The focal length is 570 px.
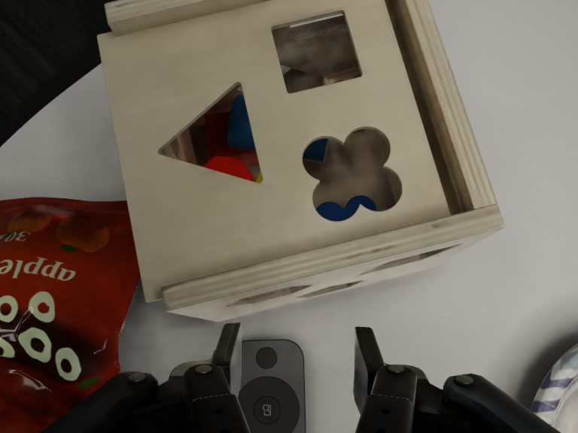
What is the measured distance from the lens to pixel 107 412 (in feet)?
0.466

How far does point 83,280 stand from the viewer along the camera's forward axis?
293mm

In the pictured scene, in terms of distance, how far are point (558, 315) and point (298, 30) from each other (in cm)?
23.6

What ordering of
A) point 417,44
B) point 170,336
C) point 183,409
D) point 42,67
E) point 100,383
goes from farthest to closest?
point 42,67, point 170,336, point 100,383, point 417,44, point 183,409

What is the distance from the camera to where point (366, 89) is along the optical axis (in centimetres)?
25.2

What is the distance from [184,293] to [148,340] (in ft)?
0.498

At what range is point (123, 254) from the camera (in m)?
0.312

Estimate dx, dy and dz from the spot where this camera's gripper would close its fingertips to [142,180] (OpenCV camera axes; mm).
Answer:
(-67, -65, 34)

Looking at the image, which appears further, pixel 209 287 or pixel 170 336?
pixel 170 336

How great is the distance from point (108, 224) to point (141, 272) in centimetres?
9.5

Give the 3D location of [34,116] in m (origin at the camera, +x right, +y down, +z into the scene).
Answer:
(-0.177, -0.069, 0.394)

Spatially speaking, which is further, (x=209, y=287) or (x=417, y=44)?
(x=417, y=44)

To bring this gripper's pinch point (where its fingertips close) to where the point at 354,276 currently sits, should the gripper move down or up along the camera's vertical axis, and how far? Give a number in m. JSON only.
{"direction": "up", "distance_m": 0.021}

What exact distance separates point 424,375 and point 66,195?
0.946 feet

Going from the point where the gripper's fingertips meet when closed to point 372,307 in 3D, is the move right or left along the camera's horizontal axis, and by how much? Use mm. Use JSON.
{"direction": "right", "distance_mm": 50}

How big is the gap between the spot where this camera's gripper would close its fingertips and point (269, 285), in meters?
0.027

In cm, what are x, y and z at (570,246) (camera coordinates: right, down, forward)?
(18.1, 2.0, 36.4)

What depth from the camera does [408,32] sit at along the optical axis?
25.3 cm

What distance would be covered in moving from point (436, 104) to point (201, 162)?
0.182 metres

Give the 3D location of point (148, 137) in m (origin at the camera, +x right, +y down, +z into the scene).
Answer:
(-0.062, -0.035, 0.250)

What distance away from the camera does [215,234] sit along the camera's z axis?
240 millimetres

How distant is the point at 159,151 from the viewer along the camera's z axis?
0.252 m

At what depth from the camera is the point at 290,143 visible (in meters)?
0.248

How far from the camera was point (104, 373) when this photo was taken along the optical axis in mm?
287

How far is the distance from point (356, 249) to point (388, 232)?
0.015 meters

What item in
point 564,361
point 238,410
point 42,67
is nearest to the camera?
point 238,410

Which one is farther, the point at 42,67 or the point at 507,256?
the point at 42,67
